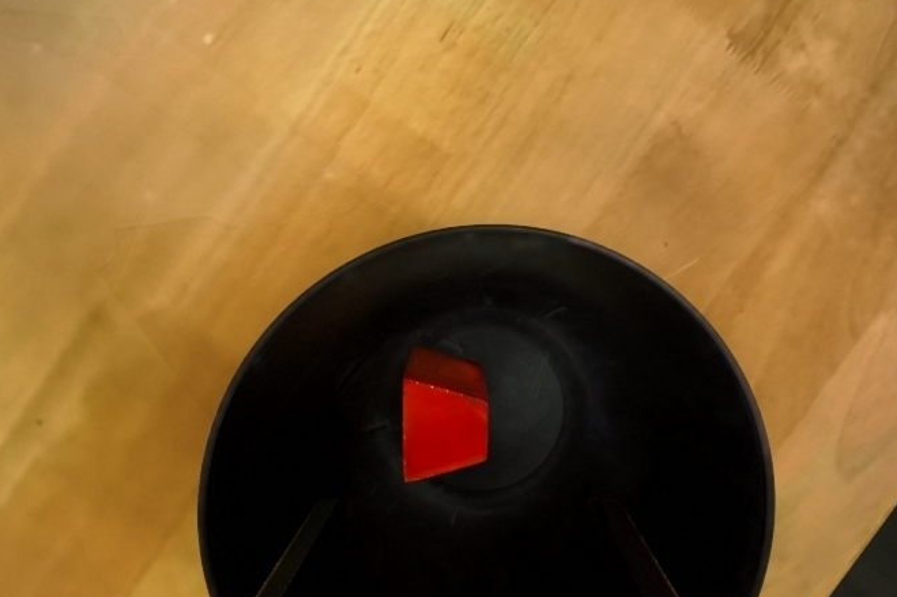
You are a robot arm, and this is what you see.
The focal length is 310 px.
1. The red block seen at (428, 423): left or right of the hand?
Left.
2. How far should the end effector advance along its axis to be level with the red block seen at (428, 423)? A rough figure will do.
4 cm.
